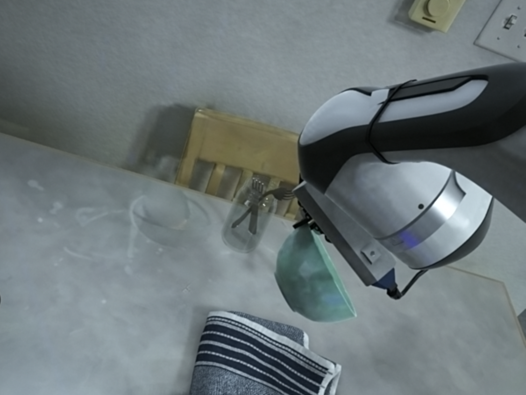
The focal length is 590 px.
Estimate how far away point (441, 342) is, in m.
1.146
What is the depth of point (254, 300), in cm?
106.7
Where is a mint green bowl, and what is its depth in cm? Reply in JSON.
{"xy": [305, 285], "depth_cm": 76.7}
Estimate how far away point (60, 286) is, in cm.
95.3
